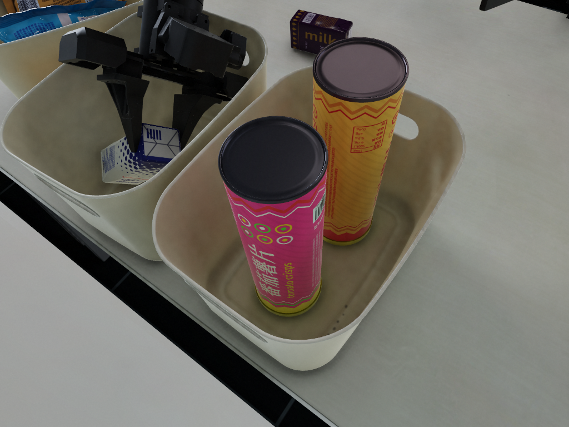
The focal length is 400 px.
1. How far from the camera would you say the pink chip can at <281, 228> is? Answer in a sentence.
The pink chip can at <281, 228> appears at a camera distance of 25.2cm.
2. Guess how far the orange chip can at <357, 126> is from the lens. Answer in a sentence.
The camera sees the orange chip can at <357, 126> at a depth of 28.6cm.
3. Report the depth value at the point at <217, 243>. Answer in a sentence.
Seen from the camera, the point at <217, 243> lies at a depth of 41.5cm.
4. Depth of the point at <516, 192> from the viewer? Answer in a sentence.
The distance from the camera to the point at <516, 192> is 47.0cm.
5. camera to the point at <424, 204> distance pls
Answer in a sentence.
The camera is separated from the point at <424, 204> by 41.1cm.
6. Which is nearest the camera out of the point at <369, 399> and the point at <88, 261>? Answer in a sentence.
Depth-wise, of the point at <369, 399> and the point at <88, 261>, the nearer is the point at <369, 399>.
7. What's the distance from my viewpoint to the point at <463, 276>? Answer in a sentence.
The camera's distance to the point at <463, 276> comes out to 41.9cm.
